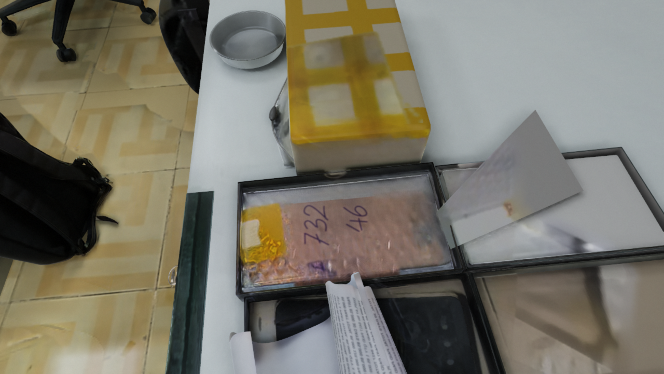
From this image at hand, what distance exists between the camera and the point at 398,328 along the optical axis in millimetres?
278

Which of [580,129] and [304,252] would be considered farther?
[580,129]

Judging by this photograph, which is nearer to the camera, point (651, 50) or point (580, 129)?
point (580, 129)

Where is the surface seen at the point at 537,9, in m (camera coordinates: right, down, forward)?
(0.262, -0.227, 0.477)

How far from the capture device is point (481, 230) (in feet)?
0.991

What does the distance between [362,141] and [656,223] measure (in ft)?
0.828

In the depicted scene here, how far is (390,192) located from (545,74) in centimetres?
24.6

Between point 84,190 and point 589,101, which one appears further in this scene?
point 84,190

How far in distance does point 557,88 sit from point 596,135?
0.068 m

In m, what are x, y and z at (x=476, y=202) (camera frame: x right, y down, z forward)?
(0.121, 0.013, 0.314)

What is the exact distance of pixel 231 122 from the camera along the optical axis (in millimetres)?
391

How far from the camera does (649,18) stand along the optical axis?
462mm

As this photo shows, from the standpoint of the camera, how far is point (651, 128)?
37.5 centimetres

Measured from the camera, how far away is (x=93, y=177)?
1.167 metres

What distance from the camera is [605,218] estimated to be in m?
0.312

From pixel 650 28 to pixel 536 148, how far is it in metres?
0.277

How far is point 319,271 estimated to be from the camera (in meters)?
0.289
